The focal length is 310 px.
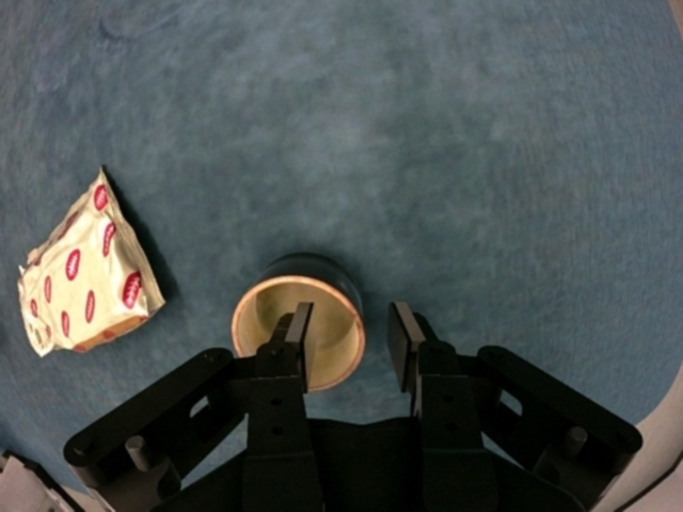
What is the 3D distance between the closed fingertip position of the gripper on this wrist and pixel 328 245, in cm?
4.5

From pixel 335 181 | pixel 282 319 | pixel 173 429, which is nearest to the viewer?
pixel 173 429

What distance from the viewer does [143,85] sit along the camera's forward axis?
132 mm

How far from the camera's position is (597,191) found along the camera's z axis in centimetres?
14.5

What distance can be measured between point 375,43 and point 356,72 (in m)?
0.019

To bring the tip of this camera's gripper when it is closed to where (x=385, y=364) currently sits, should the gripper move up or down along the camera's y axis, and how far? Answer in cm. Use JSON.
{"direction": "down", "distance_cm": 3.2}

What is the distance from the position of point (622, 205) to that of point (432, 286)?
149 millimetres

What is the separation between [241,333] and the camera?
5.13 inches

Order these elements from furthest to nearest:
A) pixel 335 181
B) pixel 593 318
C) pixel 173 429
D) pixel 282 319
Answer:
pixel 593 318 → pixel 335 181 → pixel 282 319 → pixel 173 429

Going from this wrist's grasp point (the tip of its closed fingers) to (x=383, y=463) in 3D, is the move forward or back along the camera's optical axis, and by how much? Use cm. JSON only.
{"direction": "back", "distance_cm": 8.0}

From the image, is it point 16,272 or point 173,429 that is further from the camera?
point 16,272

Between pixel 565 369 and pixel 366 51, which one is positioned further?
pixel 565 369

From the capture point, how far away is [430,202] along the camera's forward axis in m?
0.149

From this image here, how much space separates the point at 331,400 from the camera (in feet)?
0.593

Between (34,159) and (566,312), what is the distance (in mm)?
385

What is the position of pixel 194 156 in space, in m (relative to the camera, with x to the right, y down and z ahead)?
(-0.076, -0.051, 0.143)

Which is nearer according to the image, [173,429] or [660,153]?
[173,429]

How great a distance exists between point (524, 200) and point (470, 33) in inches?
3.74

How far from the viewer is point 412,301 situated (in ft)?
0.534

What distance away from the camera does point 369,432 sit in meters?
0.060

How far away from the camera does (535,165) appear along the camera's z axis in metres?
0.143

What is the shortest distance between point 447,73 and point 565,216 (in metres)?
0.105

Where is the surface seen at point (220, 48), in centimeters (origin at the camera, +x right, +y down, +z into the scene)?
(-6.3, -10.7, 12.8)

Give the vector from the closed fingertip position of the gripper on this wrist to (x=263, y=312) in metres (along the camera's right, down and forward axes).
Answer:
(-0.046, -0.001, 0.029)

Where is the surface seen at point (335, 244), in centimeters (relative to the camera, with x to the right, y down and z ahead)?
(-0.3, -0.6, 15.5)

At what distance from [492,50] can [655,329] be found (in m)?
0.271

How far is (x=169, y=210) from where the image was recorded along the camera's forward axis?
0.150m
